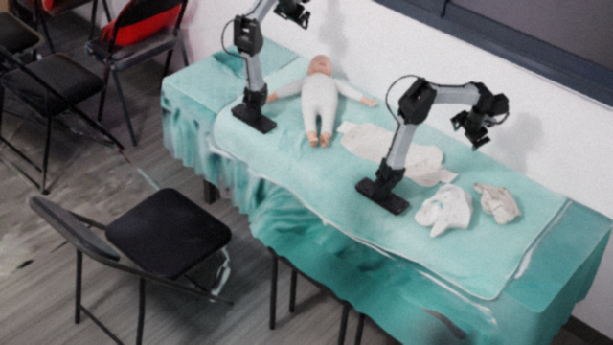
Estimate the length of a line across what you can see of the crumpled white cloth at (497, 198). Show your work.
Real span ≈ 11.6 cm
Edge pixels: (481, 207), (510, 193)
Span in the image = √((510 - 481)² + (207 - 193)²) = 32 px
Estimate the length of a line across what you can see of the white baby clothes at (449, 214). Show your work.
Real span ≈ 15.9 cm
Edge pixels: (432, 197), (464, 229)
Span in the image = √((464 - 432)² + (229 - 197)²) = 45 px
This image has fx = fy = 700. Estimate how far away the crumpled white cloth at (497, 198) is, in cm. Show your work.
Depth = focal length × real span / span in the image = 700 × 11.6 / 32 = 253.8 cm
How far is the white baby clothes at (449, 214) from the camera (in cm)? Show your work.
Depth = focal length × real span / span in the image = 700 × 15.9 / 45 = 247.3 cm
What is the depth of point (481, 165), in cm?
268.8
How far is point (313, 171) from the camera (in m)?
2.610
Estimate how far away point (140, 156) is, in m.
3.652
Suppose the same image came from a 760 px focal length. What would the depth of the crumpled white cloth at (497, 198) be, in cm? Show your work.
Depth = focal length × real span / span in the image = 760 × 11.6 / 32 = 275.5 cm
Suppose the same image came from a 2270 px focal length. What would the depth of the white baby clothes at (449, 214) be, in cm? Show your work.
Depth = focal length × real span / span in the image = 2270 × 15.9 / 45 = 802.1 cm
